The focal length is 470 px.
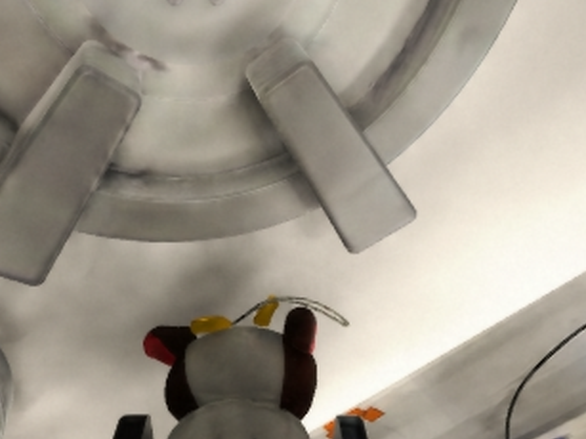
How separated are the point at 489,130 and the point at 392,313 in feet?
0.239

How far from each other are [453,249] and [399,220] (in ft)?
0.194

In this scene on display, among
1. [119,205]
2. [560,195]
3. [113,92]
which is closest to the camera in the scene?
[113,92]

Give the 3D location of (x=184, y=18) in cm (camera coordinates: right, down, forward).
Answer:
(-1.9, -3.4, 7.9)

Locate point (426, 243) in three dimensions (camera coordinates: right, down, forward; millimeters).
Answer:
(42, 8, 153)

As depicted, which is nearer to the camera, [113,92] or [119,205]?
[113,92]

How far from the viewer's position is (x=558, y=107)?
0.132 m

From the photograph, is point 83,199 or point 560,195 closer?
point 83,199

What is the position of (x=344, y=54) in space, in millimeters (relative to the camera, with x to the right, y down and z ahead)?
(10, -34, 98)

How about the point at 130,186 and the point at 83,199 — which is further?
the point at 130,186

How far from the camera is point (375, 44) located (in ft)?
0.330

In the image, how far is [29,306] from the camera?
12.6 centimetres

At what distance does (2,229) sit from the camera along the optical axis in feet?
0.267

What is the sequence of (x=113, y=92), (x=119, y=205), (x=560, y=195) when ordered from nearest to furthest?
(x=113, y=92)
(x=119, y=205)
(x=560, y=195)

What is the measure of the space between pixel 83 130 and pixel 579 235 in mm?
165

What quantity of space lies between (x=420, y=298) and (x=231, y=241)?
7.7 centimetres

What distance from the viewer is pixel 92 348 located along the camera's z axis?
0.469ft

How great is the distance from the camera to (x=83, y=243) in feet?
0.386

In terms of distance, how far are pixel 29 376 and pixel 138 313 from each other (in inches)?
1.74

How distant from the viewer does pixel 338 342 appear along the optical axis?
17.5 centimetres

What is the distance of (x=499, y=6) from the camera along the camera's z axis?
97 millimetres

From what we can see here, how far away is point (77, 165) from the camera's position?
0.256ft
